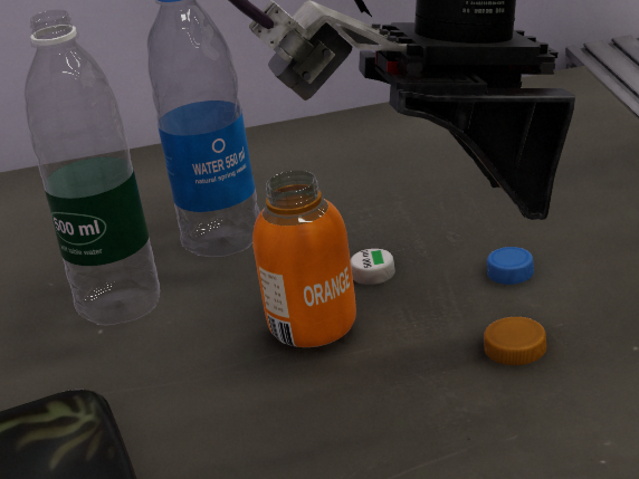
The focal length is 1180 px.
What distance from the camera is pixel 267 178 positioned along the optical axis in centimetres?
103.0

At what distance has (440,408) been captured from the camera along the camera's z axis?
72.0 cm

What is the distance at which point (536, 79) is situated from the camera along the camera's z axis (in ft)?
3.76

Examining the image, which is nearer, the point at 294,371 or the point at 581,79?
the point at 294,371

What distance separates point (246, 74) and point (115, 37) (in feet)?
0.43

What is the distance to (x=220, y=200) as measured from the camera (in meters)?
0.88

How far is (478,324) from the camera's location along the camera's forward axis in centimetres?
79.4

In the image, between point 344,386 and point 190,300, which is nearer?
point 344,386

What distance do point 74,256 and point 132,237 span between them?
4.2 centimetres

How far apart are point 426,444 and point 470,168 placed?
14.22 inches

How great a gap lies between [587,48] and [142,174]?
0.47 metres

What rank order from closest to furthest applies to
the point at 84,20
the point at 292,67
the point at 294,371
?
the point at 292,67, the point at 294,371, the point at 84,20

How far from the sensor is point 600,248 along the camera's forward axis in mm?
859

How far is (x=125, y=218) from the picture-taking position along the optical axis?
81.2 centimetres

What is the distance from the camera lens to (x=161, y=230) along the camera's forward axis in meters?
0.97

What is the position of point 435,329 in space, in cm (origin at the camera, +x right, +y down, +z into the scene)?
(7.8, 6.1, 79.4)

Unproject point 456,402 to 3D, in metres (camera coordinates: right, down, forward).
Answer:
(0.084, 0.100, 0.723)
